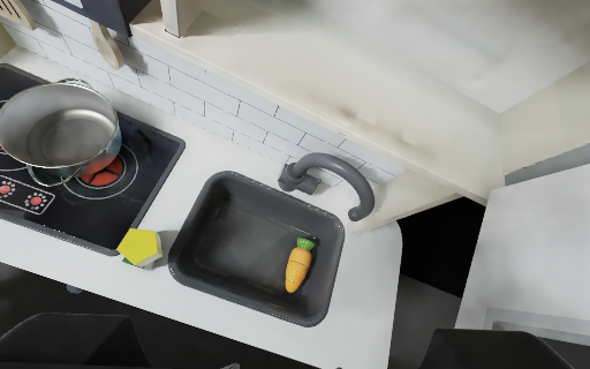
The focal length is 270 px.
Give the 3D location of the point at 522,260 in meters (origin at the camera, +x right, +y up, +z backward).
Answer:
(0.132, -0.044, -0.154)

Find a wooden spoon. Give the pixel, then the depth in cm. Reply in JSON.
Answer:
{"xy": [108, 44], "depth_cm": 29.9}

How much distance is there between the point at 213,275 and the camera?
0.418m

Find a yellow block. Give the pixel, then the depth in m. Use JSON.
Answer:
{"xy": [140, 248], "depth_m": 0.287}

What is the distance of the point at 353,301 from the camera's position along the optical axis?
41.8 centimetres

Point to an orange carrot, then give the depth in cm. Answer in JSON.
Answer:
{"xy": [296, 262], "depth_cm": 43.9}

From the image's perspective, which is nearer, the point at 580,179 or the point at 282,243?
the point at 580,179

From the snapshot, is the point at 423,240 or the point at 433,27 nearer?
the point at 433,27

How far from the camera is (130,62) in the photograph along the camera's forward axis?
0.355 metres

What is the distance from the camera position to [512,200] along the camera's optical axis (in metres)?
0.187

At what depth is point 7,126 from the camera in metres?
0.318

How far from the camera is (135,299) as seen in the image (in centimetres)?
33.3

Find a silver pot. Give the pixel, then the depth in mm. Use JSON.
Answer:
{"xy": [84, 135], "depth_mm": 377}

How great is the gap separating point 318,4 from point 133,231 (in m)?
0.290

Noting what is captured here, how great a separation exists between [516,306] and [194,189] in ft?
1.248

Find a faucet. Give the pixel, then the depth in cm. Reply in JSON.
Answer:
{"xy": [305, 181], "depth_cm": 42.0}

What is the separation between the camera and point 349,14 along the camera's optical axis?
0.221 meters

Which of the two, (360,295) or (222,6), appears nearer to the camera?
(222,6)

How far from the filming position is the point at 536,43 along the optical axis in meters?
0.198

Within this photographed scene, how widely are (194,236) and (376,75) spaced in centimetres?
33.3

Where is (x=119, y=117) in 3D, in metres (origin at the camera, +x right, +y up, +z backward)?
(-0.266, 0.102, -0.402)

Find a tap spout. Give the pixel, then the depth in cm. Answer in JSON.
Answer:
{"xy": [360, 180], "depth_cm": 33.0}

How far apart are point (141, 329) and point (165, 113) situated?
671 millimetres
